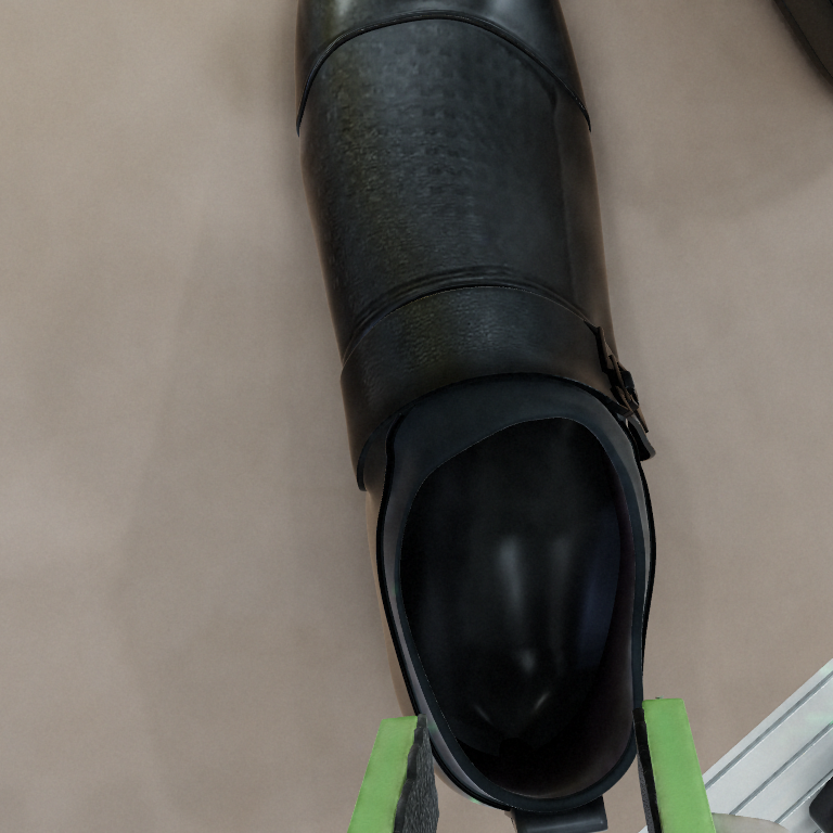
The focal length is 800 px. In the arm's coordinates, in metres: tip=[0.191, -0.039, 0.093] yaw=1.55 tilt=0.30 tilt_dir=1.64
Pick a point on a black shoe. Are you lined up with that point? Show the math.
Black shoe: pixel (510, 420)
Spot straight below the gripper: (446, 562)
Gap right in the image ≈ 0.008 m
Gap up in the image ≈ 0.057 m
Image right, in the arm's axes = (cos(yaw), sin(yaw)) = (cos(1.55), sin(1.55)) = (0.021, 1.000)
Image up, in the arm's axes = (-sin(yaw), cos(yaw)) = (-1.000, 0.021)
Move = gap right · image right + gap up · image up = 0.008 · (0.021, 1.000) + 0.057 · (-1.000, 0.021) = (-0.057, 0.009) m
Goal = tip + move = (0.191, -0.039) + (-0.057, 0.009) = (0.134, -0.030) m
Distance to move = √((-0.057)² + 0.009²) = 0.058 m
Lined up (within 0.02 m)? 0.058 ≥ 0.02, so no
